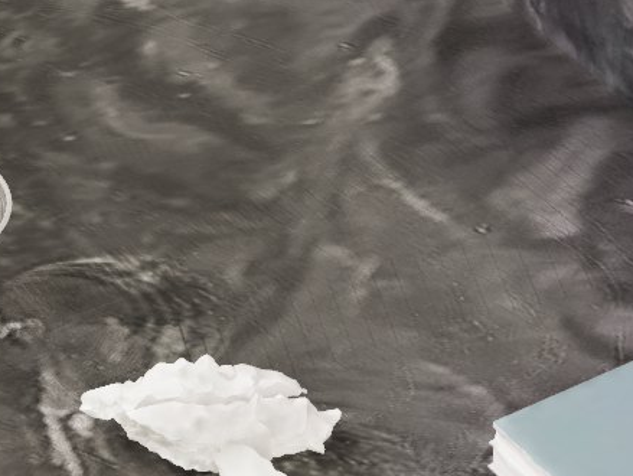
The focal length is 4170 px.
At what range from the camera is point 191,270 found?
210.6 cm

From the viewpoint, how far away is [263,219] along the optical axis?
2140 mm

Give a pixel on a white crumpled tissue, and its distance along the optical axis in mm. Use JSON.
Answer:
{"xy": [215, 413], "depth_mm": 1956}

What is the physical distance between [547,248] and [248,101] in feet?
0.654

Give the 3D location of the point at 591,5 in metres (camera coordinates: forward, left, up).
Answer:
(2.220, -0.146, 0.124)

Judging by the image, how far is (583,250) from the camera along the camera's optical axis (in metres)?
2.121

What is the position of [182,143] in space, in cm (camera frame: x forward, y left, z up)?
(219.2, 7.0, 5.0)

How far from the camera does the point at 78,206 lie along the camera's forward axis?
84.53 inches

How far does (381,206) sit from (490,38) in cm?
16.5

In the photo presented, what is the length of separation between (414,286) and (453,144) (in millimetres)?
123

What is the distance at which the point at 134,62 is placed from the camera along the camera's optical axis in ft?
7.383

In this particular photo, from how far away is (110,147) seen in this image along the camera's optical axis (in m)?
2.188

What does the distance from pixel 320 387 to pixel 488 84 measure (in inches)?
10.71

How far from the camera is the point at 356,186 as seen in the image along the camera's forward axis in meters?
2.163

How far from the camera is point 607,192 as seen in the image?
2.161m
